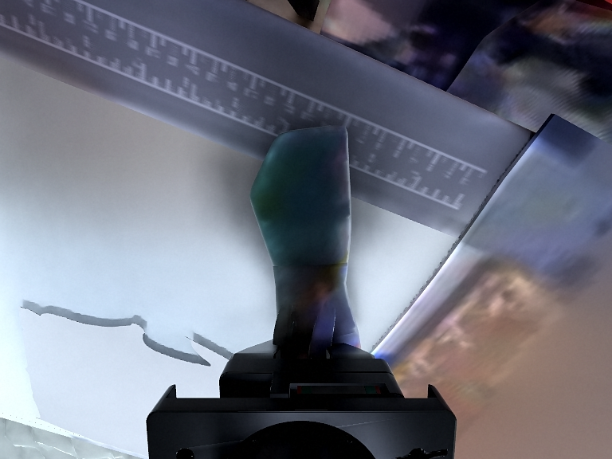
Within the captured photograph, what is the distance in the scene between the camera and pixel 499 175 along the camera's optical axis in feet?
0.468

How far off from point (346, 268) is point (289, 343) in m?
0.055

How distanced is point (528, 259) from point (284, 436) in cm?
16.6

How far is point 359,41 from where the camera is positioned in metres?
0.411

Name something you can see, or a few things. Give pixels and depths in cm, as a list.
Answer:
- dark teal cloth (304,175): 14.4 cm

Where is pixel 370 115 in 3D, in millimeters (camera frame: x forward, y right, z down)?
(135, 32, -56)

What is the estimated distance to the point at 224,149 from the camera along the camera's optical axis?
5.98 inches

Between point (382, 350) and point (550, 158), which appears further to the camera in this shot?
point (382, 350)

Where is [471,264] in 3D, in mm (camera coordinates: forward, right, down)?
(167, 102, 21)

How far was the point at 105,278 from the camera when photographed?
8.42 inches

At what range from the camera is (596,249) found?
15.3 centimetres

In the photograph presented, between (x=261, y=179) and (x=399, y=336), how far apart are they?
154 mm

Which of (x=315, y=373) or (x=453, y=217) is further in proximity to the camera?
(x=453, y=217)

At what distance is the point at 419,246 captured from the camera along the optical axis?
0.169 m

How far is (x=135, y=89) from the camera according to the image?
0.141 m

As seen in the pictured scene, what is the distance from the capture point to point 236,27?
0.404 feet

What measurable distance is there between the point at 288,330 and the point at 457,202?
4.57 inches

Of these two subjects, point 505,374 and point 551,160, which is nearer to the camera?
point 551,160
